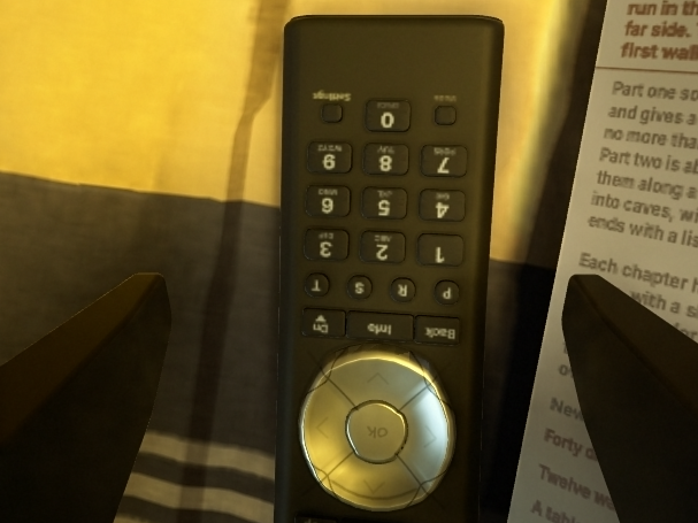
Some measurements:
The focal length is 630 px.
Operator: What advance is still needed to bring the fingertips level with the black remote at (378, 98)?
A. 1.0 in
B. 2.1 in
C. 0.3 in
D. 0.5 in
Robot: B
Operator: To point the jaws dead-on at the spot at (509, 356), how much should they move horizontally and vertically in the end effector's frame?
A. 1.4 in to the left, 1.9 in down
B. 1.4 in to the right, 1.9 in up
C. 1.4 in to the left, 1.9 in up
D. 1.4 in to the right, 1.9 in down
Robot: D
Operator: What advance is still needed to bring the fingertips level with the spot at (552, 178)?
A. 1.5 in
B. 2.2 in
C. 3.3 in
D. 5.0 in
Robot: B
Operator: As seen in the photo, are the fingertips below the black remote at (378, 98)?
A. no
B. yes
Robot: B
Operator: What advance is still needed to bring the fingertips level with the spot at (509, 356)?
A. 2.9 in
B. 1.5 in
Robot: B
